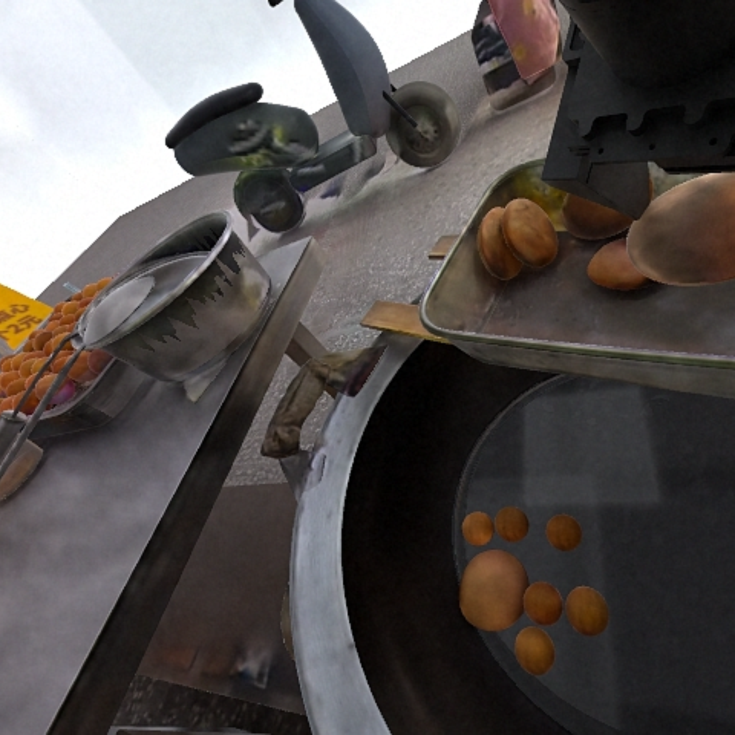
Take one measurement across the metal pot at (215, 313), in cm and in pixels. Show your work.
Real size ~ 17.0 cm
Edge pixels: (114, 357), (252, 254)
Apparent size = sqrt((252 - 114)**2 + (357 - 254)**2) = 172 px
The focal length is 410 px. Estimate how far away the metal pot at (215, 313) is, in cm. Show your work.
Depth = focal length * real size / apparent size = 410 * 17.0 / 172 = 40.5 cm
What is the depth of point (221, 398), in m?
0.404
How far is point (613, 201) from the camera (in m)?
0.217
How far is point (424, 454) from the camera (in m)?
0.538
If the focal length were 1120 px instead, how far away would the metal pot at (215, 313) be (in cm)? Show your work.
Depth = focal length * real size / apparent size = 1120 * 17.0 / 172 = 110.7 cm
